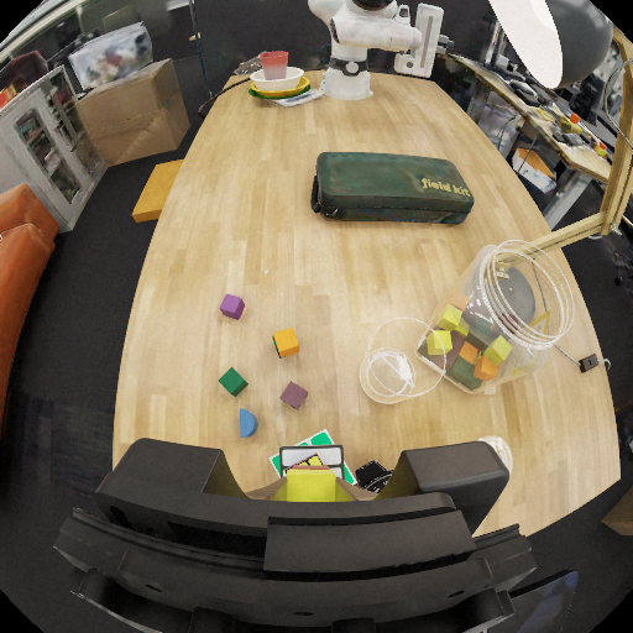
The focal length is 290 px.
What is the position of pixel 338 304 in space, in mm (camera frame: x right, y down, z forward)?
(32, -17, 426)

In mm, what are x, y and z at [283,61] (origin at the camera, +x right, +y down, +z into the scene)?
(-96, -751, 608)

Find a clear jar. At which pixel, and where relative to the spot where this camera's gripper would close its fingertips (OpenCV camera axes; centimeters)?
(534,312), offset (29.7, -9.8, 16.9)

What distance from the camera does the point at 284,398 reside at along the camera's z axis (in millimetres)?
341

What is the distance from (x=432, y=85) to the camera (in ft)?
2.888

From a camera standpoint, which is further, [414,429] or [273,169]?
[273,169]

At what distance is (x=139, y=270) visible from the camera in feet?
4.246

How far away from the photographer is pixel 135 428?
1.111 ft

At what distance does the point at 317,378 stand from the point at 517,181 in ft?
2.468

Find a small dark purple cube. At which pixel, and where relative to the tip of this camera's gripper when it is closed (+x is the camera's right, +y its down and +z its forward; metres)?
(297, 399), offset (-0.019, 0.010, 0.200)

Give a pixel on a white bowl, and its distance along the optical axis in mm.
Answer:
(292,80), 656 mm

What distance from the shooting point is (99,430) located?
94.7cm

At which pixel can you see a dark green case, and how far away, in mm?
(370,194), 438 mm

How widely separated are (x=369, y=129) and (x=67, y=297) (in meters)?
1.730

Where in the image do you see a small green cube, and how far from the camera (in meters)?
(236, 380), 0.350 meters

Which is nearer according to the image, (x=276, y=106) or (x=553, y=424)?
(x=553, y=424)

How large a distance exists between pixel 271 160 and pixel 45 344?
1.598 metres

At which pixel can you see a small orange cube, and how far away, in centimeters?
(284, 339), 34.7 centimeters

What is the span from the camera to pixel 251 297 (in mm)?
430

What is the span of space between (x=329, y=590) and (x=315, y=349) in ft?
1.227

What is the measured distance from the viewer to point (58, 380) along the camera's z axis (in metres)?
1.026

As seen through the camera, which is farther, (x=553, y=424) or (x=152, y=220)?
(x=152, y=220)

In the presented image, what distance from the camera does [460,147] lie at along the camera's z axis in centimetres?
64.3
